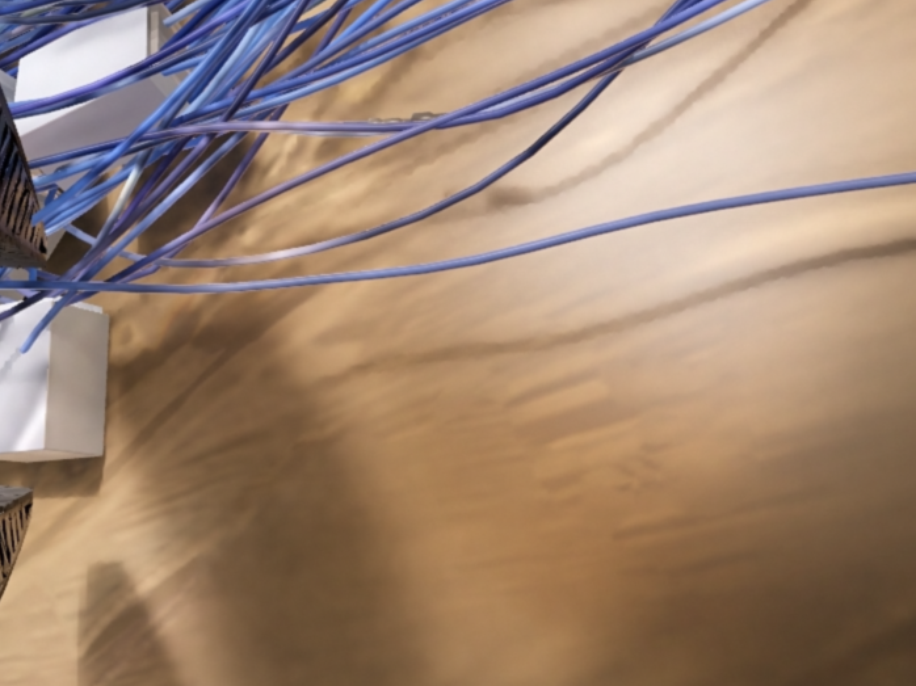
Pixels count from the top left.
Operator: Is the surface at <247, 455> less than 120 mm from the gripper's fingertips? Return JSON.
Robot: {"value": true}
Operator: What left/right and up/down correction puts the surface at <357, 108> dead ahead of the jaws, in mm? Return JSON. Use signs: + is right and down.
Robot: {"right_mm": 66, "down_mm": -53}
Operator: For a student exercise: find the displacement, in the gripper frame, from the fingertips to the surface at <171, 381>. Measure in mm. Return JSON. Positive means right and down and forward.
Robot: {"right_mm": 24, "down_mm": 0, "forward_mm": 18}
Operator: What's the approach distance from the fingertips to the surface at <357, 108>, in mm? Return JSON.
Robot: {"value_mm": 6}
